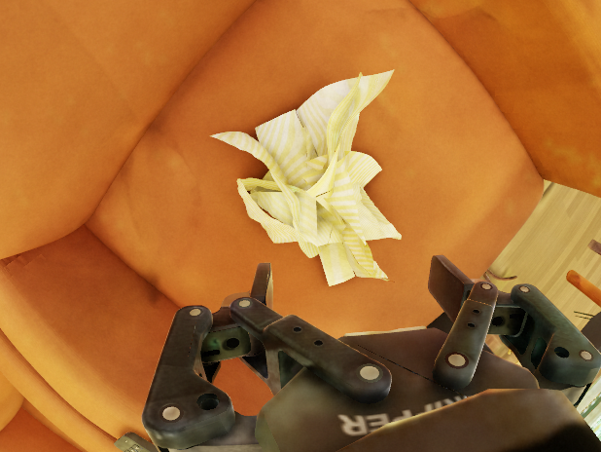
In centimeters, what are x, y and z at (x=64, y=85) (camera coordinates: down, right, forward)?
(-10.8, -18.1, 17.3)

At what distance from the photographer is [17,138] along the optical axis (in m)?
0.165

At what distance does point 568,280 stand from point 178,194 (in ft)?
2.017

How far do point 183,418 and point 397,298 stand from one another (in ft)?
1.379

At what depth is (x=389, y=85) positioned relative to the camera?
0.346 m

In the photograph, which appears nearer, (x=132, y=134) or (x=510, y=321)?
(x=510, y=321)

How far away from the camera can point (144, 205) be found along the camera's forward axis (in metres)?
0.381

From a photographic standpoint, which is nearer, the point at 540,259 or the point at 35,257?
the point at 35,257

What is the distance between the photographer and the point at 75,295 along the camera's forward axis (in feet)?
0.997

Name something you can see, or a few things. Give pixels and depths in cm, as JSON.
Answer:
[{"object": "yellow striped cloth", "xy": [315, 160], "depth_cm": 31.2}]

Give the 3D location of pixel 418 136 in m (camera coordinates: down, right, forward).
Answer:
(-0.114, 0.151, 0.366)

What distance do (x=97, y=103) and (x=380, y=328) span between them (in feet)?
1.549

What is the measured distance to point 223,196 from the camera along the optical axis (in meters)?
0.379

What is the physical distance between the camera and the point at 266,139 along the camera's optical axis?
0.344 m

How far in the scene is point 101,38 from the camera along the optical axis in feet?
0.555

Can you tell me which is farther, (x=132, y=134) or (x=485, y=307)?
(x=132, y=134)

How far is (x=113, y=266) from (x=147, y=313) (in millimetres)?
88

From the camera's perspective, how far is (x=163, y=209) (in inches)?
15.09
